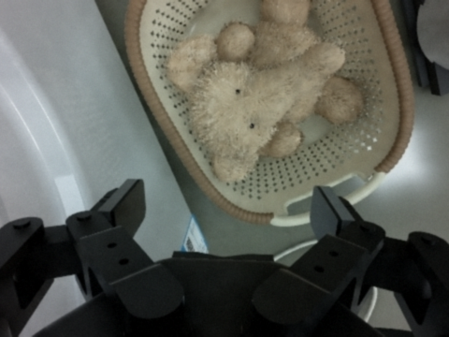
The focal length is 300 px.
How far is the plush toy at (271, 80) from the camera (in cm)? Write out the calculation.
True span ~ 17.3 cm
Edges: (188, 121), (343, 45)
Apparent span = sqrt((343 - 188)**2 + (121 - 45)**2) = 173 px
Depth = focal length * true span / apparent span = 300 * 17.3 / 173 = 30.0 cm
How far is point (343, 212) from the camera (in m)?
0.118
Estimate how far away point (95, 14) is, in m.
0.365
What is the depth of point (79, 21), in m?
0.319
